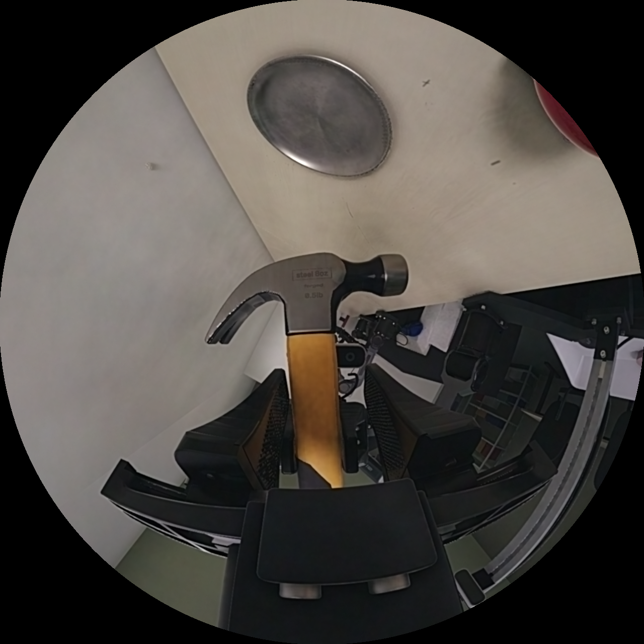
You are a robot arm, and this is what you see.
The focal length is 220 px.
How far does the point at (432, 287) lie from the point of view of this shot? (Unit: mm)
Around 532 mm
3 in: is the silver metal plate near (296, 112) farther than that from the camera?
Yes
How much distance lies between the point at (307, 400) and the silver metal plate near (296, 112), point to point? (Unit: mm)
Around 328 mm
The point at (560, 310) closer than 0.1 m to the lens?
No
